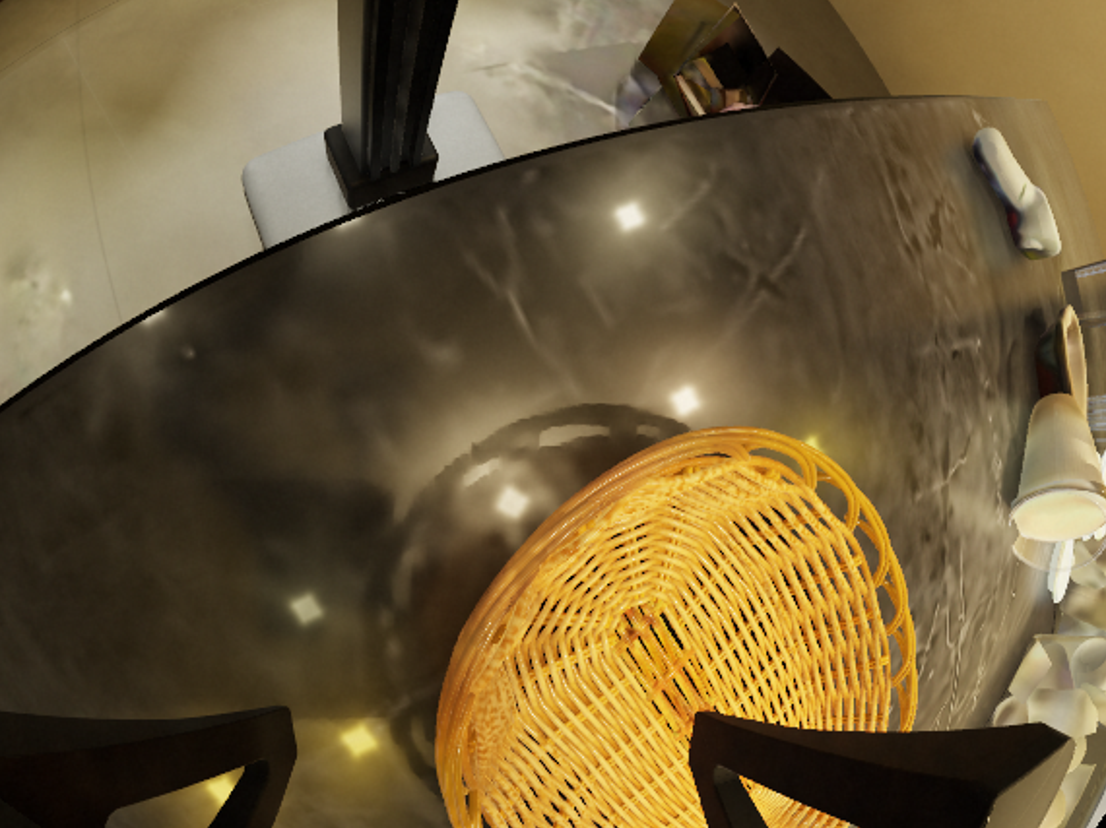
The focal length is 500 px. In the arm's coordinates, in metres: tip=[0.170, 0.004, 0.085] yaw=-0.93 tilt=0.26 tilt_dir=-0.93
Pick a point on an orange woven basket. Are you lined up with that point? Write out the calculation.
Orange woven basket: at (736, 479)
Going straight down, the gripper lands at: (481, 728)
Error right in the picture ~ 0.071 m
Error up in the picture ~ 0.055 m
Picture right, in the arm's axes = (cos(yaw), sin(yaw)) = (cos(-0.93), sin(-0.93)) = (0.598, -0.802)
Picture up, in the arm's axes = (-sin(yaw), cos(yaw)) = (0.802, 0.598)
Move = error right * picture right + error up * picture up = 0.071 * (0.598, -0.802) + 0.055 * (0.802, 0.598) = (0.087, -0.024) m
Goal = tip + move = (0.170, 0.004) + (0.087, -0.024) = (0.257, -0.020) m
Length of the move = sqrt(0.087**2 + (-0.024)**2) = 0.090 m
Lined up (within 0.02 m)? 0.090 >= 0.02, so no
